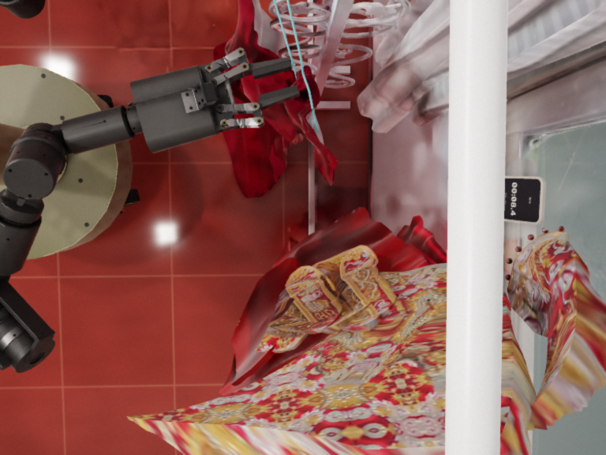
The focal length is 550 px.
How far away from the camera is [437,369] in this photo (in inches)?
17.32

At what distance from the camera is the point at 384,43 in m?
1.48

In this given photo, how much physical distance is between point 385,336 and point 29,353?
55.4cm

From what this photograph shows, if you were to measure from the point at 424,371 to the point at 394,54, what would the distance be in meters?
0.79

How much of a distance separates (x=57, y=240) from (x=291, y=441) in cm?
144.8

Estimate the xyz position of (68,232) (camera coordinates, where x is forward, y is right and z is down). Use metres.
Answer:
(1.634, -0.693, 0.015)

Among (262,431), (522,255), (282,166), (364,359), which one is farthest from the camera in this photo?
(282,166)

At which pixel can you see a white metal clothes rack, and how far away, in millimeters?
[326, 371], 482 millimeters

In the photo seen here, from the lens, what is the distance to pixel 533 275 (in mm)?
618

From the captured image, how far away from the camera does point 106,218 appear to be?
5.567 feet

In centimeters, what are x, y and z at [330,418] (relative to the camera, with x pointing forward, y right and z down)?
(39.0, 1.9, 13.4)

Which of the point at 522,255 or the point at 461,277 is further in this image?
the point at 522,255

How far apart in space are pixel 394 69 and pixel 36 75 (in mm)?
1082

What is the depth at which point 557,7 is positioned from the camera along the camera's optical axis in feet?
2.09

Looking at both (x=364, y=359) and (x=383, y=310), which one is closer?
(x=364, y=359)

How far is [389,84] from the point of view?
121.0 cm

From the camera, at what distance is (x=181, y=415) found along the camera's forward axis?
0.43 meters

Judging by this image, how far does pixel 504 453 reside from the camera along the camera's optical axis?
34.3cm
